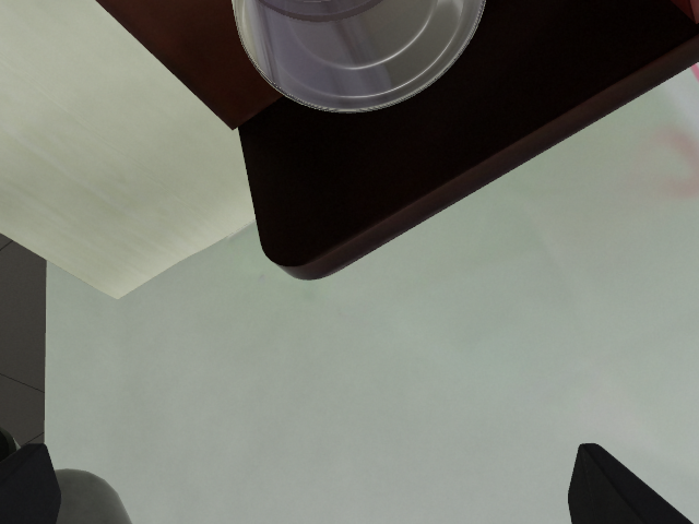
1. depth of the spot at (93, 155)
67 cm
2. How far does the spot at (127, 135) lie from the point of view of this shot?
66 cm
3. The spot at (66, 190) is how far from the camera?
69 cm
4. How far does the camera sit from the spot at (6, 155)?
65 cm
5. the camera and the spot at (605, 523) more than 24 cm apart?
No
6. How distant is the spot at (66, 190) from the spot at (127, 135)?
9 cm
